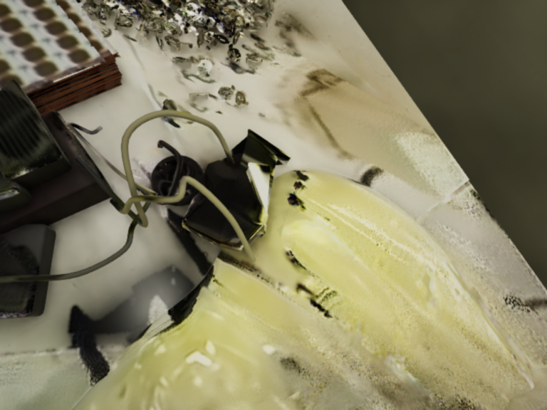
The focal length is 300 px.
> Say how far the surface at 181,148 is from the empty circuit board at 90,30.
approx 14.0 centimeters
> Find the distance between the empty circuit board at 90,30 and the camera.
Looks like 29.9 centimeters.
> How far is it from the surface at 119,25 over to the surface at 332,236?
Straight line: 33.1 centimeters.
